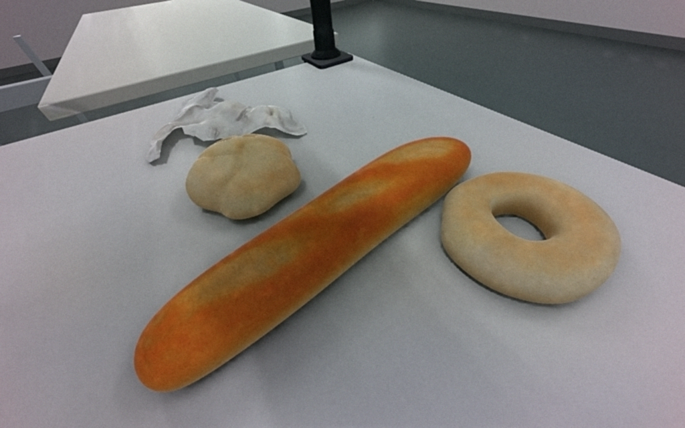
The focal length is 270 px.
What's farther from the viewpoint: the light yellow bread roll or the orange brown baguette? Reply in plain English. Given the light yellow bread roll and the orange brown baguette, the farther one from the lens is the light yellow bread roll.
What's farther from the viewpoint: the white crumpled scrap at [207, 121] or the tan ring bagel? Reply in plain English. Given the white crumpled scrap at [207, 121] and the tan ring bagel, the farther one from the lens is the white crumpled scrap.
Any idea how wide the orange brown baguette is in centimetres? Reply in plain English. Width-wise, the orange brown baguette comes in at 5.3cm.
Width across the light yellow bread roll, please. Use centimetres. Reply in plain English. The real-world width of the light yellow bread roll is close to 9.5cm.
